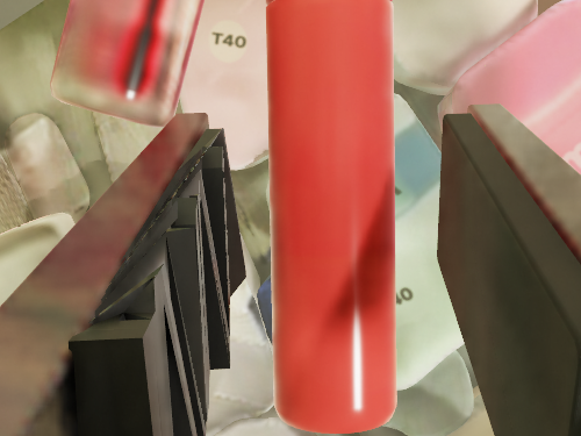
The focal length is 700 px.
| the spot at <521, 151> vs the spot at <309, 238> closest | the spot at <521, 151> |
| spatial distance the orange red lip gloss at <356, 170> to the spot at <521, 151> | 26 millimetres |
| the spot at <474, 145> z distance from camera | 68 millimetres |
